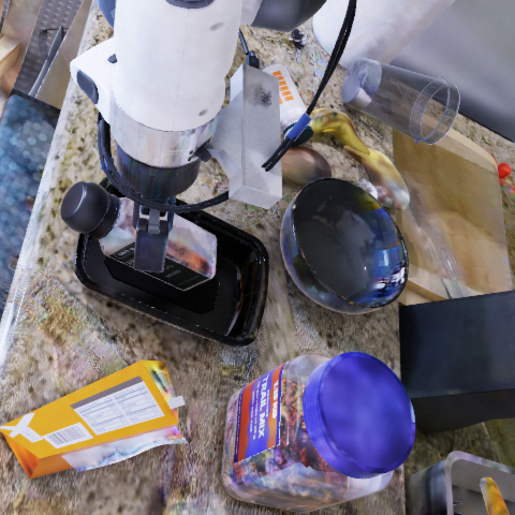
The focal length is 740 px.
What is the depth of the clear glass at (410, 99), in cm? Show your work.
True size ≈ 17.9 cm
Edges: (350, 66), (453, 123)
Size in the image = √((453 − 350)² + (123 − 66)²) = 118 px
Distance from the camera = focal length × true size ÷ size in the image = 740 × 17.9 ÷ 118 = 112.3 cm
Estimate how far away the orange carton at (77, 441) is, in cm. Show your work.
True size ≈ 15.2 cm
Edges: (22, 467), (175, 396)
Size in the image = √((175 − 22)² + (467 − 396)²) = 169 px
Distance from the camera = focal length × true size ÷ size in the image = 740 × 15.2 ÷ 169 = 66.6 cm
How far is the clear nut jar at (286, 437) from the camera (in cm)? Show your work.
True size ≈ 14.5 cm
Edges: (254, 380), (325, 507)
Size in the image = √((325 − 254)² + (507 − 380)²) = 145 px
Distance from the camera = focal length × true size ÷ size in the image = 740 × 14.5 ÷ 145 = 74.0 cm
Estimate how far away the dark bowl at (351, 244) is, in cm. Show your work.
True size ≈ 18.0 cm
Edges: (299, 191), (385, 305)
Size in the image = √((385 − 299)² + (305 − 191)²) = 143 px
Distance from the camera = focal length × true size ÷ size in the image = 740 × 18.0 ÷ 143 = 93.1 cm
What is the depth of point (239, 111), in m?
0.635
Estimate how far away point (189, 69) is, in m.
0.505
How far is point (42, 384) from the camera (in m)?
0.714
